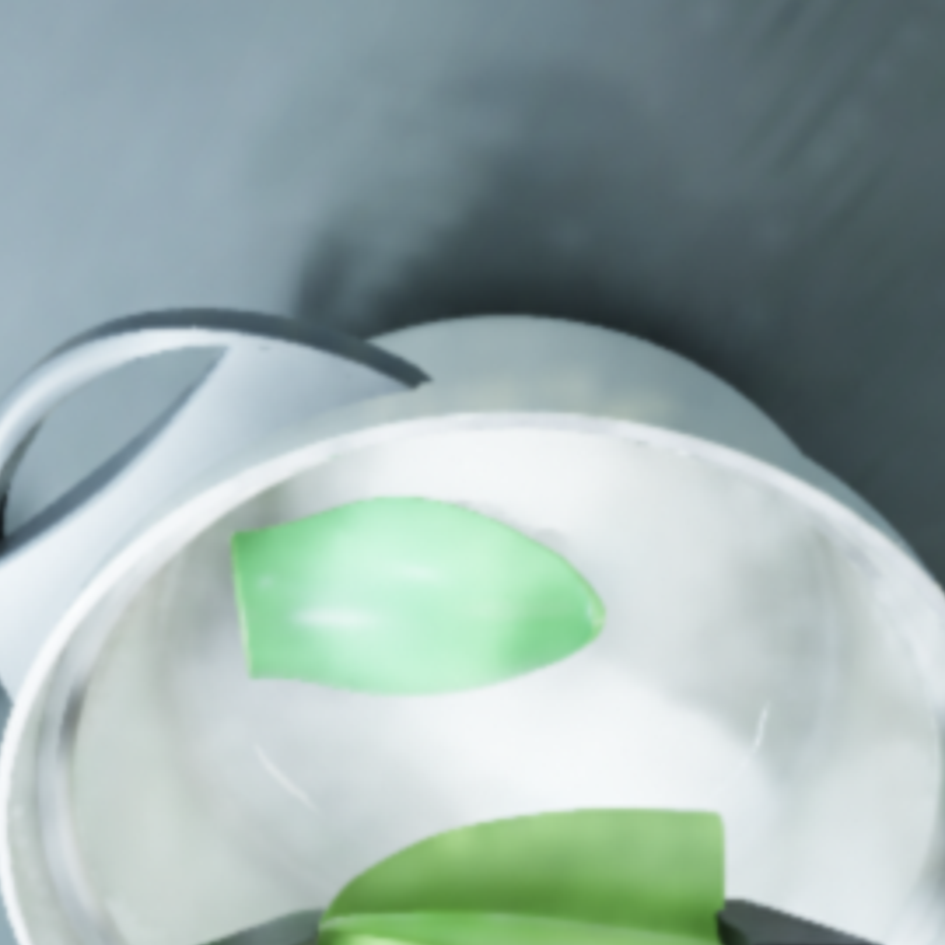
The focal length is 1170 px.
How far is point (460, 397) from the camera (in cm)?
11.0
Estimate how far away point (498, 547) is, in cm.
17.0
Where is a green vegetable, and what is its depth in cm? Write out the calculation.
Pixel: (411, 593)
Edges: (234, 596), (597, 596)
Size in the image = 597 - 234 = 363 px
Physical size ≈ 5.3 cm
Distance from the camera = focal length * physical size / size in the image = 1170 * 5.3 / 363 = 17.1 cm
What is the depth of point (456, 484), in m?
0.17
